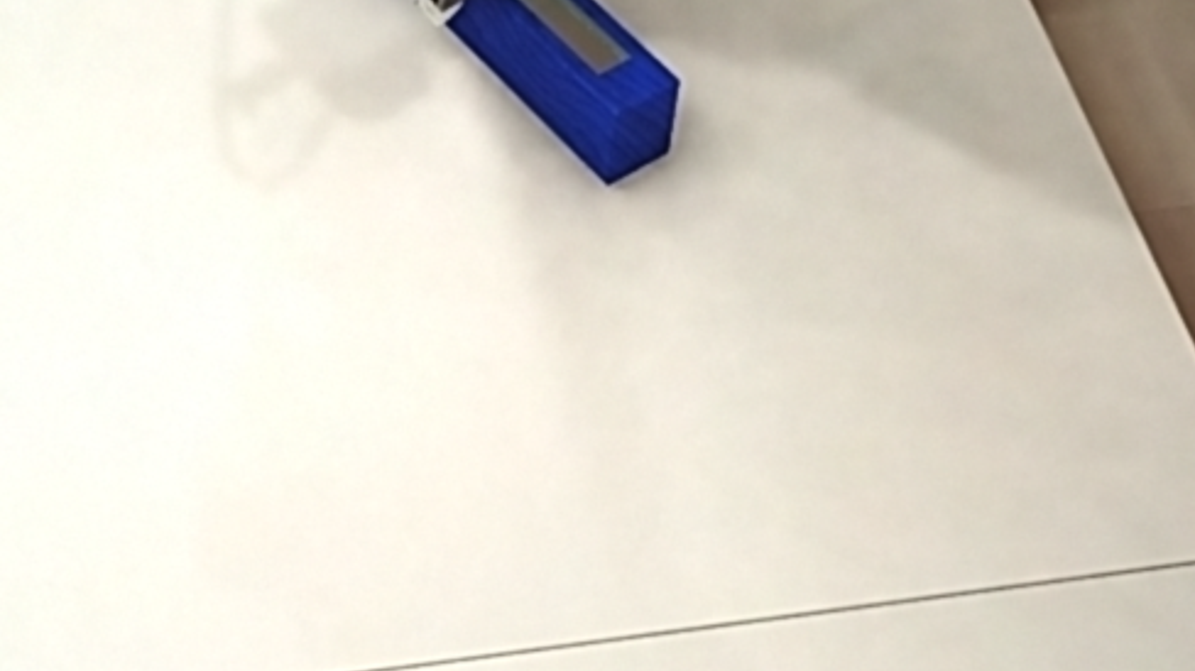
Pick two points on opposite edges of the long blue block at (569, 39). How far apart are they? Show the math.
Real size: about 4.2 cm
Opposite edges: (516, 97), (600, 7)
Apparent size = sqrt((600 - 516)^2 + (97 - 7)^2) = 123 px
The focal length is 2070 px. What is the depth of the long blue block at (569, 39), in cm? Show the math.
Depth = focal length * real size / apparent size = 2070 * 4.2 / 123 = 70.7 cm
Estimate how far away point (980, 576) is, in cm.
57.8
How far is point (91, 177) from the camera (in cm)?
67.7
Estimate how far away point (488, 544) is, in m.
0.590
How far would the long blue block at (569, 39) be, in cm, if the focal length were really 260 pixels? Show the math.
Depth = focal length * real size / apparent size = 260 * 4.2 / 123 = 8.9 cm
